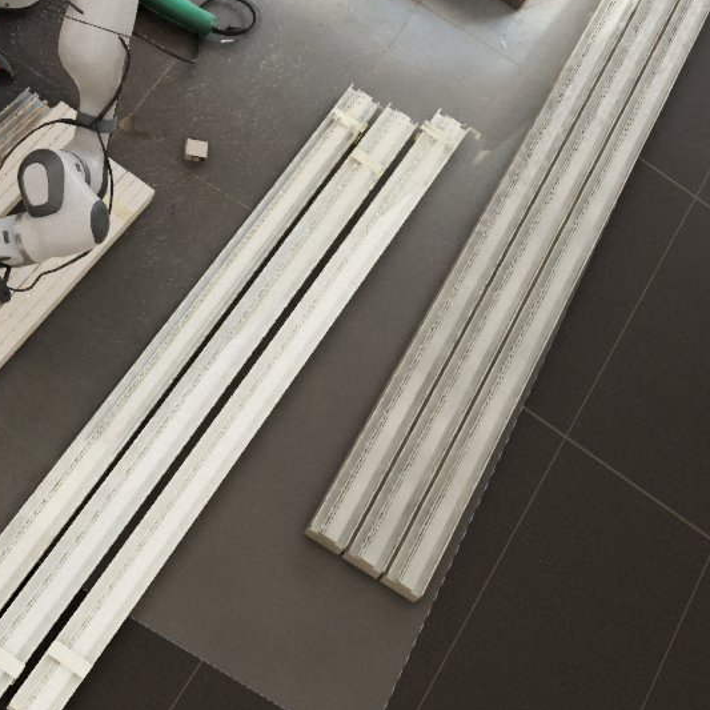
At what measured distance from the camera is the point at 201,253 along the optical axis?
2.855 metres

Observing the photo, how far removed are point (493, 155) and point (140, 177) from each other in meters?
0.780

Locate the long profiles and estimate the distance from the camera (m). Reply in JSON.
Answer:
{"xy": [492, 382], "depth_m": 2.912}

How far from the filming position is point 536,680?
2718 millimetres

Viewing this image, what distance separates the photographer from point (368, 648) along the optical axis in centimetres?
263.8

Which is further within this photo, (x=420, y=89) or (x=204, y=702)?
(x=420, y=89)

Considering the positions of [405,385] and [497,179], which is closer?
[405,385]

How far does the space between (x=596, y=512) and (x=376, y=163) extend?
0.814 metres

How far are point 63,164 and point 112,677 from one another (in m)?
0.844

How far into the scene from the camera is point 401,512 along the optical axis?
8.929 feet

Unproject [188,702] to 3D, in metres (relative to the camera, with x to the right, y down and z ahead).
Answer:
(-0.276, 0.575, 2.497)

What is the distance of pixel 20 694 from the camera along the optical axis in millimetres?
2383

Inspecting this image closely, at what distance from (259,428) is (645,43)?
1372 millimetres

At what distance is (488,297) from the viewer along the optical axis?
2.992 metres

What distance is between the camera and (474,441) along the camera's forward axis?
2832mm

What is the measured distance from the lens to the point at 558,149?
10.671 ft

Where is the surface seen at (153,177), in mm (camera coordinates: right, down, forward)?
(-392, -345, 2890)

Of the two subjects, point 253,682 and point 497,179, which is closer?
point 253,682
